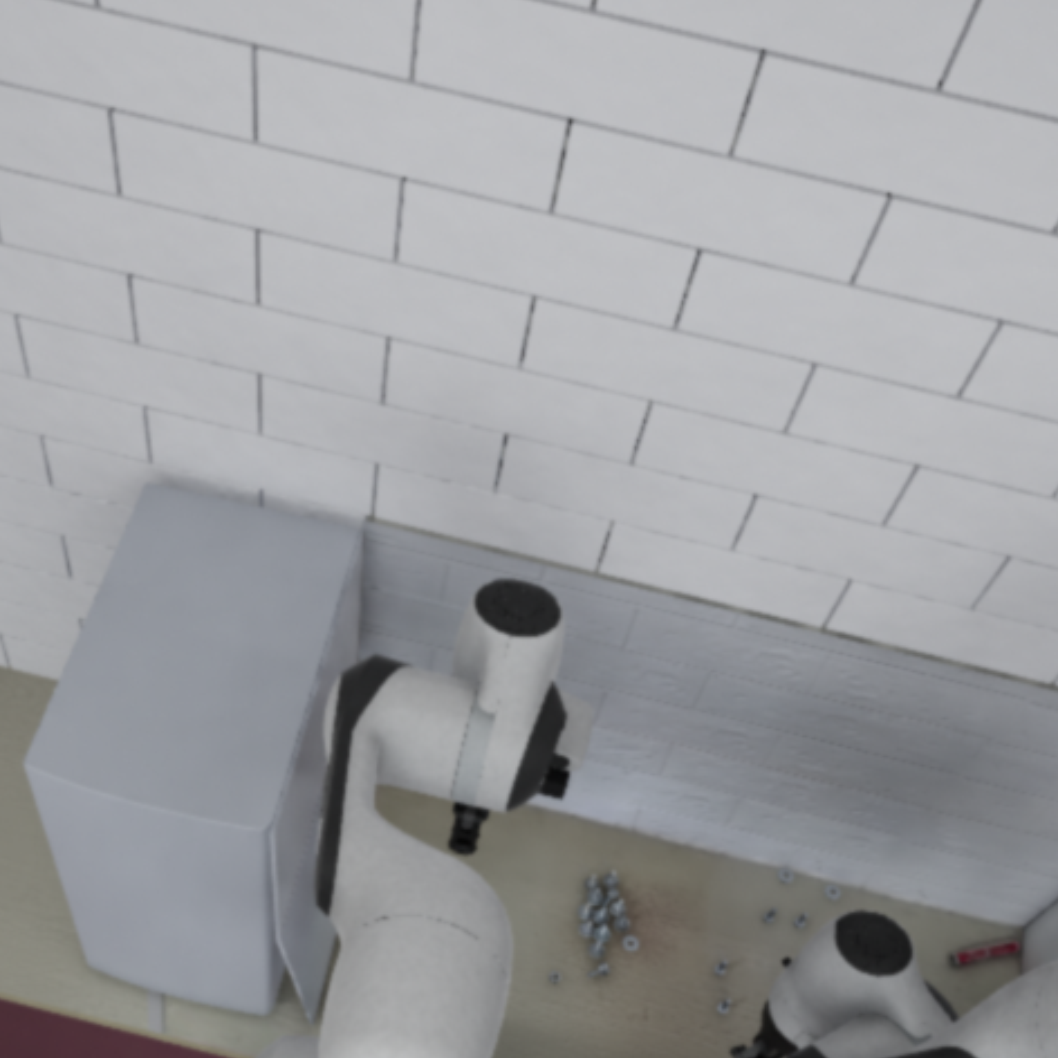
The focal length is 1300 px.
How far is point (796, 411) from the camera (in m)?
1.077
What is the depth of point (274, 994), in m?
1.459
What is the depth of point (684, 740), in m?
1.493
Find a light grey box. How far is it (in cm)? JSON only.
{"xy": [162, 695], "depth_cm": 116.9}
